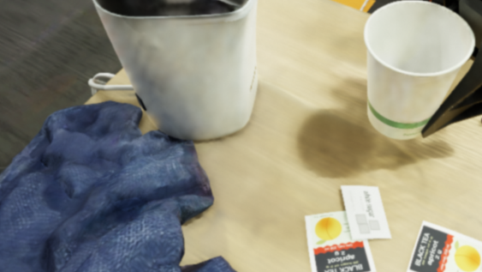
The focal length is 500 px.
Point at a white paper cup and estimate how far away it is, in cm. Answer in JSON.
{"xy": [417, 71], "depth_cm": 48.5}
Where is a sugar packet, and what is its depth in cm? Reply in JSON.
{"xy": [366, 220], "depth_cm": 47.7}
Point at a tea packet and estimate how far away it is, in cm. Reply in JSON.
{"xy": [452, 267], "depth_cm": 44.9}
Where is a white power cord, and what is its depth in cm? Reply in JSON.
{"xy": [95, 81], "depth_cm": 62.0}
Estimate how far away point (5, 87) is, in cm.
161.1
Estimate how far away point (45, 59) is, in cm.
168.1
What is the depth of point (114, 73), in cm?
163.1
